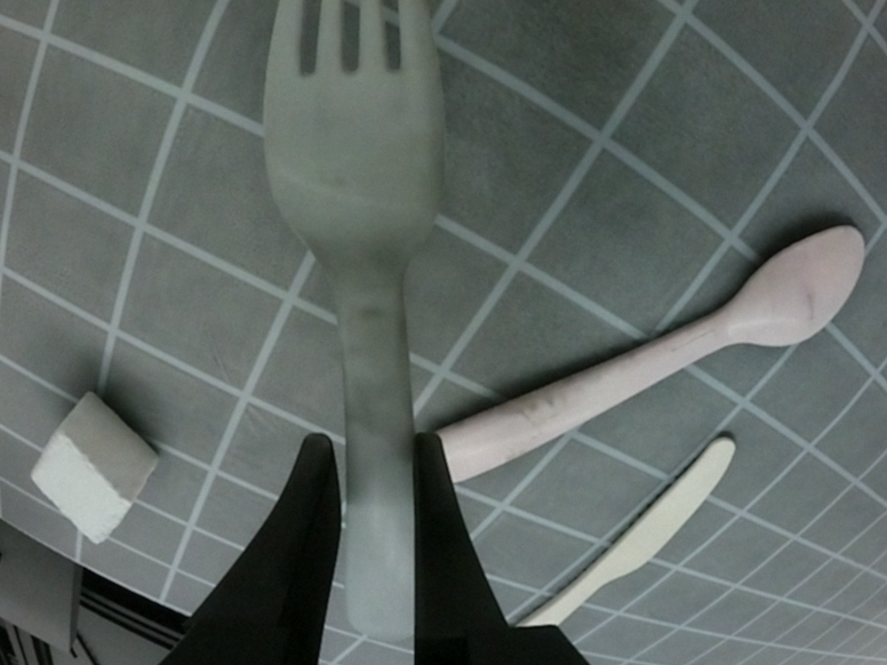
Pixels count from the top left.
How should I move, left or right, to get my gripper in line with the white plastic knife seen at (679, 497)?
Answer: Right.
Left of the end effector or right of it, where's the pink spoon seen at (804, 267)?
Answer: Right.
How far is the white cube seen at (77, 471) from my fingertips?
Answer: About 11cm.
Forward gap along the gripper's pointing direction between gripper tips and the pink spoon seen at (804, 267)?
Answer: About 4cm.
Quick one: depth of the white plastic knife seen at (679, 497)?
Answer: About 18cm.
